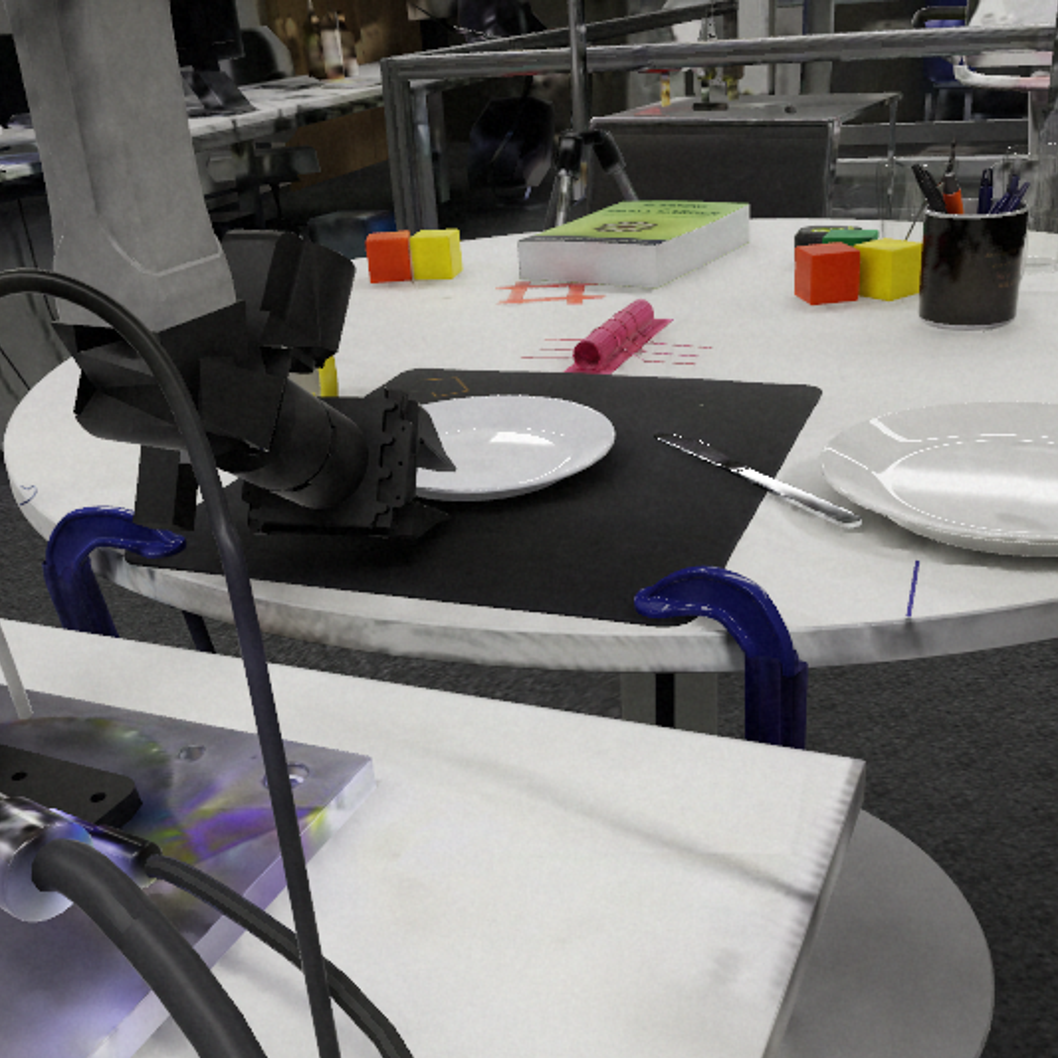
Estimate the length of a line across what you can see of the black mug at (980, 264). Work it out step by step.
Real size ≈ 9.1 cm
Edge pixels: (921, 261), (1026, 268)
Apparent size = sqrt((1026 - 921)^2 + (268 - 261)^2) = 105 px
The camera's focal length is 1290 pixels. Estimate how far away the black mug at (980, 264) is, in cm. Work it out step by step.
Distance from the camera = focal length * real size / apparent size = 1290 * 9.1 / 105 = 111.8 cm
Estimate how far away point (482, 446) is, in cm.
93.3
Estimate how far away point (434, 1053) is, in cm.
38.7
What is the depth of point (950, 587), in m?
0.70
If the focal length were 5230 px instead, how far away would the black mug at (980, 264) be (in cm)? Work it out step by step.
Distance from the camera = focal length * real size / apparent size = 5230 * 9.1 / 105 = 453.3 cm
